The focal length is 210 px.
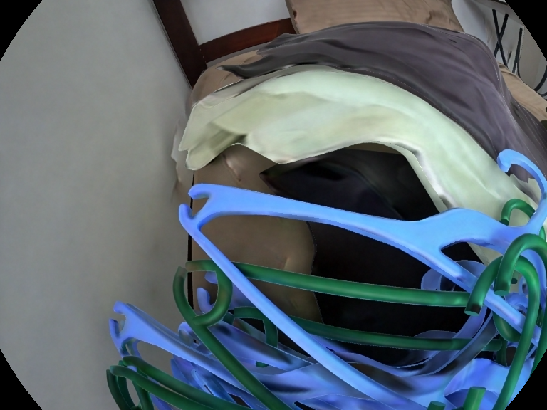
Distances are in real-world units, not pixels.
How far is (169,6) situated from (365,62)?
63.7 cm

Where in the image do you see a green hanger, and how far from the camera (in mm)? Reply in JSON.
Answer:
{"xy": [160, 391], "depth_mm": 71}

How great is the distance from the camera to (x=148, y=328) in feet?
0.372

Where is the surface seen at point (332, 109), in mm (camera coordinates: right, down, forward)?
(47, -77, 155)

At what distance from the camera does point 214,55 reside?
0.543 metres

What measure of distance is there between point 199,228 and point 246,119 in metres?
0.142

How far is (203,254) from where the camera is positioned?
0.196 m

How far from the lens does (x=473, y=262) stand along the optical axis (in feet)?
0.279

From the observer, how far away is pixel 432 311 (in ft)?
0.372

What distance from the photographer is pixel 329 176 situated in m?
0.172

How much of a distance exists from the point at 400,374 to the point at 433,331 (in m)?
0.042

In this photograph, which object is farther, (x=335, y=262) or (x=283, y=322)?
(x=335, y=262)

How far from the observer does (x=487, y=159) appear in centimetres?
10.8

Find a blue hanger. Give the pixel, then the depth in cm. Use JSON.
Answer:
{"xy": [498, 238], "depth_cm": 6.9}

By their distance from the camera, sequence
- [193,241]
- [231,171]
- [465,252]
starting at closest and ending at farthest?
[465,252]
[193,241]
[231,171]

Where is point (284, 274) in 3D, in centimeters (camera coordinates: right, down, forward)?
(0.6, 3.7, 10.9)

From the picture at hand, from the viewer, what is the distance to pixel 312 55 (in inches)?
6.70

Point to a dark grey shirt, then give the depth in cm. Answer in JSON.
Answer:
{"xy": [448, 61], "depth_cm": 12.0}

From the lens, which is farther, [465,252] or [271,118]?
[271,118]

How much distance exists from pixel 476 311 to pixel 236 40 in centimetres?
75.3
